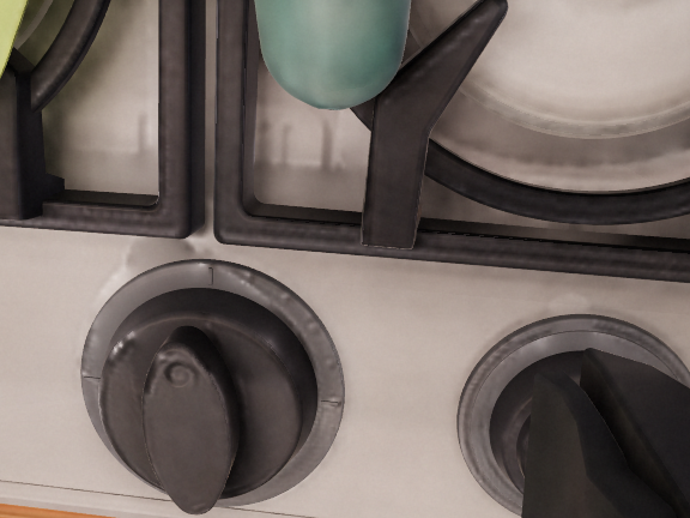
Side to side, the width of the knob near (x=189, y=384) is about 46 mm.
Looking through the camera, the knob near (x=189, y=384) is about 168 mm away.
